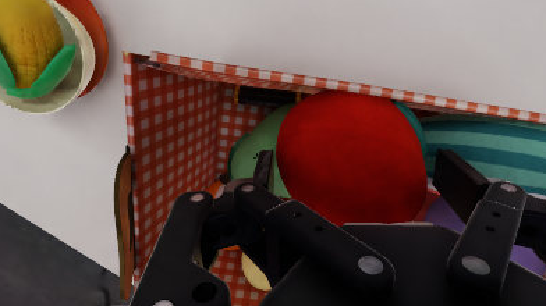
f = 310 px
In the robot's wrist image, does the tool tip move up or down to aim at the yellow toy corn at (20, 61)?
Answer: Up.
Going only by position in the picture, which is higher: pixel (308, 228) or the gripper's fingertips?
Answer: The gripper's fingertips.
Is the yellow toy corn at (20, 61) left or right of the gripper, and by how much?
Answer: 19.9 cm to the left.
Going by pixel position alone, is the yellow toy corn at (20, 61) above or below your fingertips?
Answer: Above.
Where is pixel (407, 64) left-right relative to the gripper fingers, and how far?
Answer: 5.7 cm to the right.
